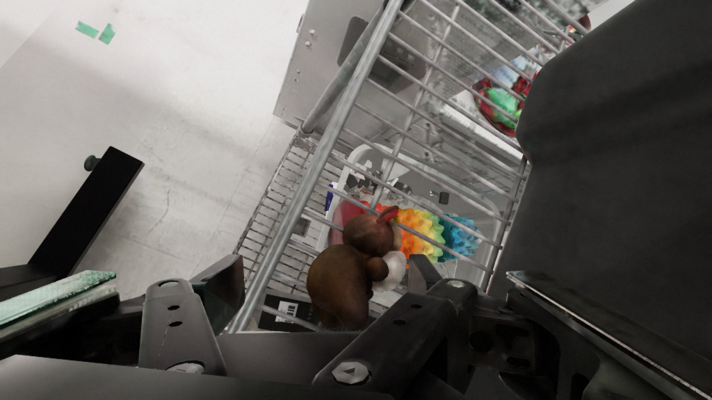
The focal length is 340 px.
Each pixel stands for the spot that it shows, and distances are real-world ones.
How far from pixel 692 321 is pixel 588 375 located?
0.328ft

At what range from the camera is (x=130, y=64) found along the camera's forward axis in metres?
0.84

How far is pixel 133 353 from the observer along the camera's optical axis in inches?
3.69

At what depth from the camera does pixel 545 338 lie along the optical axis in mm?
91

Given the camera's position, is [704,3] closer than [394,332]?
No

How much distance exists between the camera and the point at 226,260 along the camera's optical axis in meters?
0.13

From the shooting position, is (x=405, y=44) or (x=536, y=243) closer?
(x=536, y=243)

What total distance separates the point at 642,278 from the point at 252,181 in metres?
0.86

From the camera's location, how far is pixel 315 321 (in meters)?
0.67

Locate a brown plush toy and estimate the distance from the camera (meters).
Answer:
[352,277], 0.168 meters

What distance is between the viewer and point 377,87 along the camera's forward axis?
23.5 centimetres

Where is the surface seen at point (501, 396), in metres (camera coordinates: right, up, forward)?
(0.066, -0.088, 0.155)

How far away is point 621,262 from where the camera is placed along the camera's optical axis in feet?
0.53

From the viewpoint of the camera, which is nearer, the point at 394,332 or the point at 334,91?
the point at 394,332

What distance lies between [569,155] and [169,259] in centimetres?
85.4

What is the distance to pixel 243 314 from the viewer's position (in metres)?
0.19

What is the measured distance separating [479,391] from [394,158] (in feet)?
0.47

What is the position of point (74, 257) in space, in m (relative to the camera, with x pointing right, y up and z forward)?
(-0.557, -0.114, 0.680)
